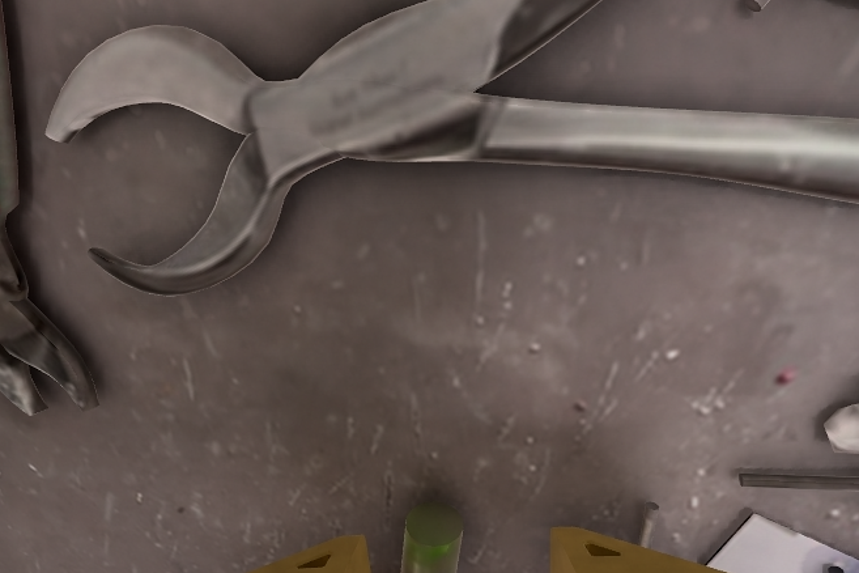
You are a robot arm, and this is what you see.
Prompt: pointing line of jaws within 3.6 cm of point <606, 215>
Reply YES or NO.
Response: NO

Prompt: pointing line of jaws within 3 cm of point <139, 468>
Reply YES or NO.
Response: NO

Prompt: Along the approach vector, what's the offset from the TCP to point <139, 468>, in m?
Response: 0.019 m

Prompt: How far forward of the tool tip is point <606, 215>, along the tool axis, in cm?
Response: 0.6 cm

